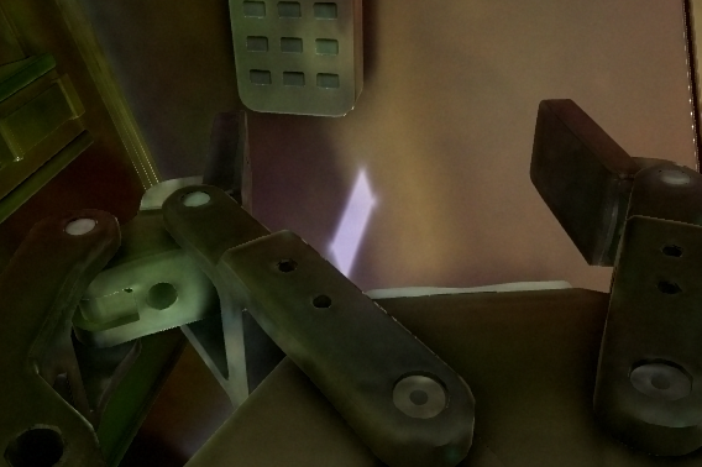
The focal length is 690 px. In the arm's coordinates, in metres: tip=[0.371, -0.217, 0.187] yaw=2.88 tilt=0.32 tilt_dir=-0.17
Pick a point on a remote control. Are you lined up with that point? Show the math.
Remote control: pixel (312, 59)
Spot straight below the gripper: (432, 13)
Gap right in the image ≈ -0.040 m
Gap up in the image ≈ -0.013 m
Image right, in the arm's axes = (cos(yaw), sin(yaw)) = (cos(2.88), sin(2.88)) = (-0.966, 0.259)
Image up, in the arm's axes = (-sin(yaw), cos(yaw)) = (-0.259, -0.966)
Move = gap right × image right + gap up × image up = -0.040 × (-0.966, 0.259) + (-0.013) × (-0.259, -0.966) = (0.042, 0.002) m
Target = tip + move = (0.371, -0.217) + (0.042, 0.002) = (0.413, -0.215) m
Distance to move = √(0.042² + 0.002²) = 0.042 m
Lined up (within 0.02 m)? 0.042 ≥ 0.02, so no
